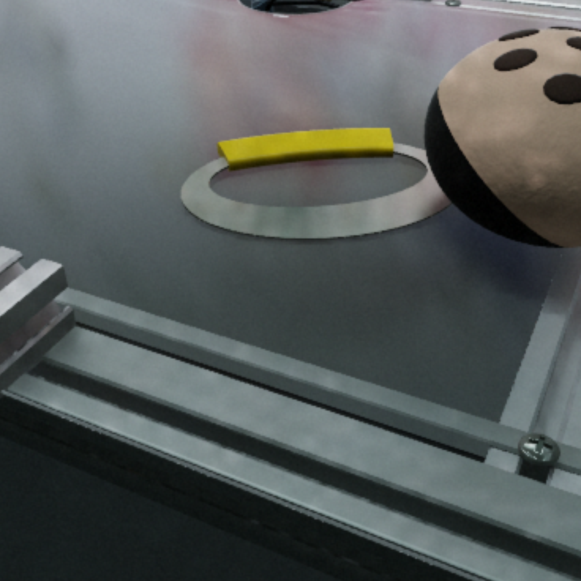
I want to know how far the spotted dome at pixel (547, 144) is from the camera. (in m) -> 0.282 m
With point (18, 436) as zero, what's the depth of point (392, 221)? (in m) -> 0.074 m
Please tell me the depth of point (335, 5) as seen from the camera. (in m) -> 0.606 m
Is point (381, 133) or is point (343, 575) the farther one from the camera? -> Point (381, 133)
